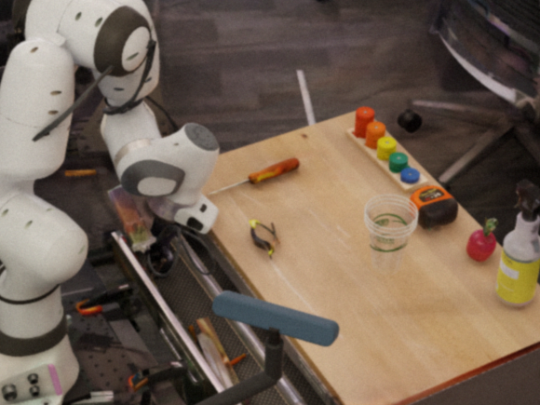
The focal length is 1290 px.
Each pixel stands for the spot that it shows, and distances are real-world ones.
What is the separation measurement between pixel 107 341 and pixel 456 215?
0.683 metres

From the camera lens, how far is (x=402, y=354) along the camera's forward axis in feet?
7.075

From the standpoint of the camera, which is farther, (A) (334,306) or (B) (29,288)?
(A) (334,306)

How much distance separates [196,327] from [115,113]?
1.696 feet

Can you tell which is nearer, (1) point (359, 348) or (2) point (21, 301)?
(2) point (21, 301)

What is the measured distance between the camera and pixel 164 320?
2329mm

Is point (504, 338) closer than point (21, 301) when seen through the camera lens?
No

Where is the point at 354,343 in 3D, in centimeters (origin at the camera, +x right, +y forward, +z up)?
(14.3, 217.4, -23.8)

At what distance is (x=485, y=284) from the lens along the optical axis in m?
2.287

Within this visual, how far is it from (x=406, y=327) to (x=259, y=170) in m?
0.491

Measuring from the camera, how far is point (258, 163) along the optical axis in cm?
253.9

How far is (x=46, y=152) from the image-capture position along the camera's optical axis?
1.873 metres

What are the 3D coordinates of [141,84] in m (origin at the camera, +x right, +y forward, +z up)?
(-0.193, 1.934, 0.177)

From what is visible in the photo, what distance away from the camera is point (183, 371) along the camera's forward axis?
7.255ft

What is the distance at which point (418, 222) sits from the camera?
2.394 meters

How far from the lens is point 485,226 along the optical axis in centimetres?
228.5

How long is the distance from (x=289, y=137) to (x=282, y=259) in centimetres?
36.1
